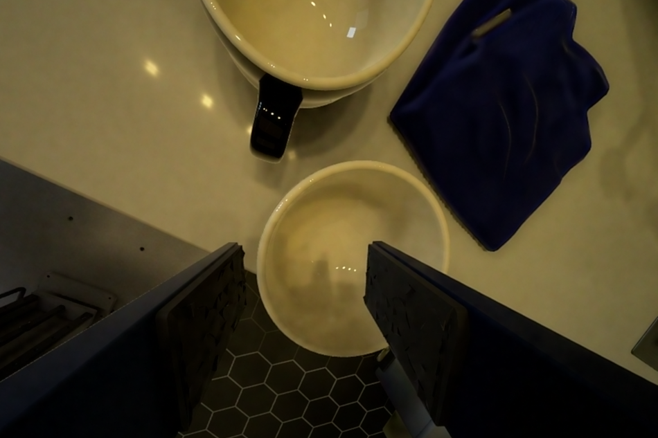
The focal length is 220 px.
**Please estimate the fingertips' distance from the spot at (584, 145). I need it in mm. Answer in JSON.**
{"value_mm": 269}

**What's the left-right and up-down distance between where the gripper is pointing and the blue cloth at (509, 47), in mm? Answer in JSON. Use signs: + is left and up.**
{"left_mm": -146, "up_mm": 131}

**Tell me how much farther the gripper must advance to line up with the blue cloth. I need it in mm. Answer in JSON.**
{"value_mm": 101}

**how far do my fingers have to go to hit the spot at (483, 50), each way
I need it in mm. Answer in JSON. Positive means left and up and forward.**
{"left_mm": -123, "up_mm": 125, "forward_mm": 94}

